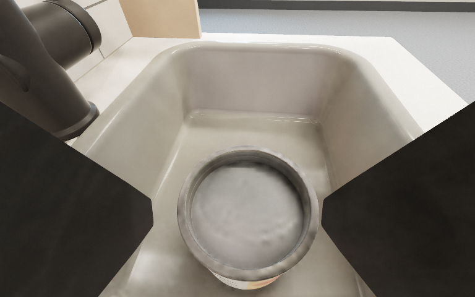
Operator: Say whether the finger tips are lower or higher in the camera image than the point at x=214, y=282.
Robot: higher
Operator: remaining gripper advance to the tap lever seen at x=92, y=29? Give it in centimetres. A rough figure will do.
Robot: 5 cm
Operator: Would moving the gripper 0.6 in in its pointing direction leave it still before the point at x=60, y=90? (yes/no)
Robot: yes
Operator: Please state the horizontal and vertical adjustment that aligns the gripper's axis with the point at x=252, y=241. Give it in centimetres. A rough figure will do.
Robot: right: 1 cm / down: 2 cm
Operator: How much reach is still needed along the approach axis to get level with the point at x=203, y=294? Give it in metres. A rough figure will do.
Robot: 0.02 m
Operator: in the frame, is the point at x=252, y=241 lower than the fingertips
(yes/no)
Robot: yes
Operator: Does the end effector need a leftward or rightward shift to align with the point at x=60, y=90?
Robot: left
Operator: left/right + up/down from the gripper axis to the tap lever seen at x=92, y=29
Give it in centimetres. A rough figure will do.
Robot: left: 8 cm / up: 8 cm
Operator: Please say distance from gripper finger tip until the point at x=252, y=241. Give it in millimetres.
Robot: 20 mm
